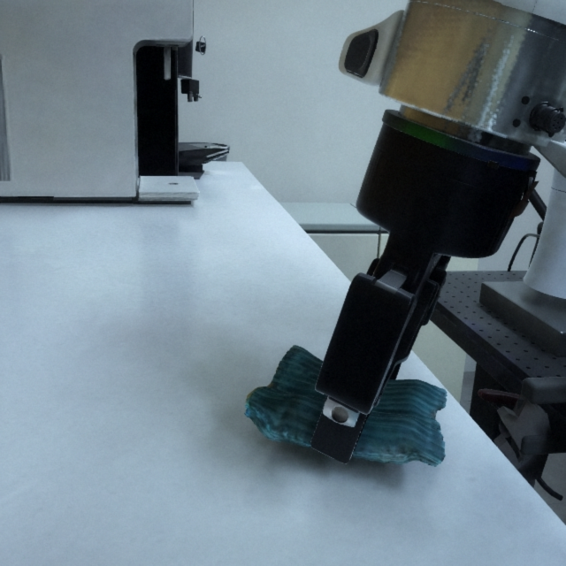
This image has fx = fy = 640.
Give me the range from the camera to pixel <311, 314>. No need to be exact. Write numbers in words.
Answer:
Twenty-three inches
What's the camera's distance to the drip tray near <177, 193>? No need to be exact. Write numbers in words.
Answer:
Forty-one inches
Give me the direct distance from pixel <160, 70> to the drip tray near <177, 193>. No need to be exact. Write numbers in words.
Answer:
Fourteen inches
